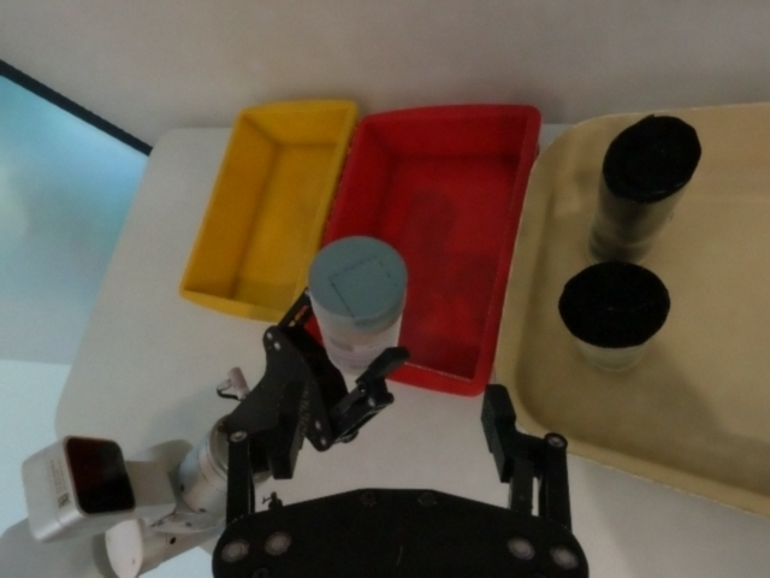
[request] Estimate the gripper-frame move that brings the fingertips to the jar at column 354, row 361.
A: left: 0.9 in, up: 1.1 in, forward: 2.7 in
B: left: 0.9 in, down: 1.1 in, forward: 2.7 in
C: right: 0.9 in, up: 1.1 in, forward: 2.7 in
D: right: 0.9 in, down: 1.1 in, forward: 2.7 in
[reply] B
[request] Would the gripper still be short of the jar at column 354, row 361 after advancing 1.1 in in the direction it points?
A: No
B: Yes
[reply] B
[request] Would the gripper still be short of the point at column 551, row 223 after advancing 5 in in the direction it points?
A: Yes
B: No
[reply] A
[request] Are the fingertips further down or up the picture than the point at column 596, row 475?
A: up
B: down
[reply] A
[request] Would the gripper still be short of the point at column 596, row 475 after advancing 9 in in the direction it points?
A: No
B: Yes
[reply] A
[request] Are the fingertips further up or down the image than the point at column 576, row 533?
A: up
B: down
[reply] A
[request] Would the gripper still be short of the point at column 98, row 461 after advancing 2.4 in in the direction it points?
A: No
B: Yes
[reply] A
